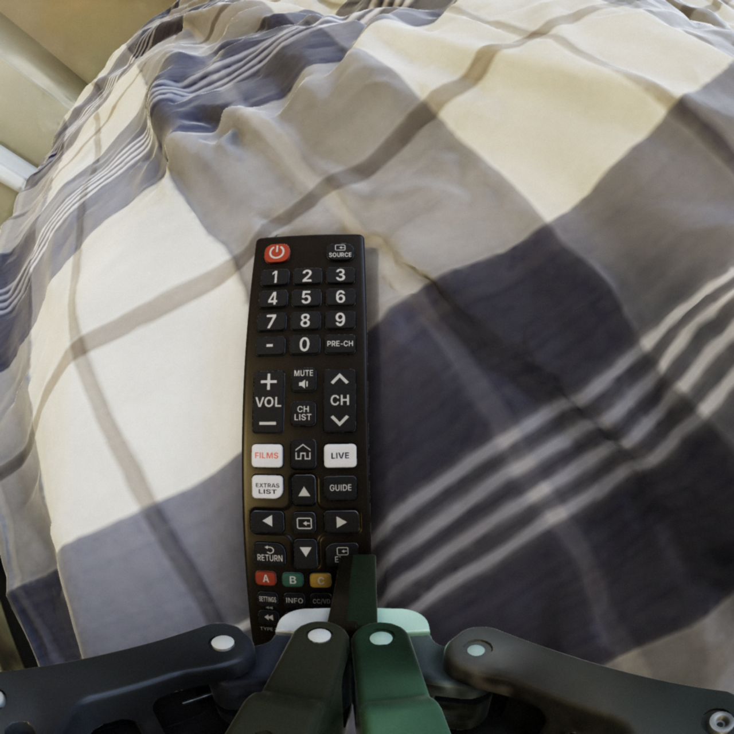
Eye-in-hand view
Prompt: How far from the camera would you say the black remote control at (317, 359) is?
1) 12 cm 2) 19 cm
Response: 1

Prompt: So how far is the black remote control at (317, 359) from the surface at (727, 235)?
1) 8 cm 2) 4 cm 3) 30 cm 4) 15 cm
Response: 4

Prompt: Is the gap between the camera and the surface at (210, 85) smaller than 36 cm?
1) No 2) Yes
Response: 2

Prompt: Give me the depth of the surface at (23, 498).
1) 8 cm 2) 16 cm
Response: 2

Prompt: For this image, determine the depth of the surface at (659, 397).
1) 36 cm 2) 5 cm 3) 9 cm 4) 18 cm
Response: 3

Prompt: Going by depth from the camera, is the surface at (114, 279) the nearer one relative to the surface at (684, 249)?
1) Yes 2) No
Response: 2

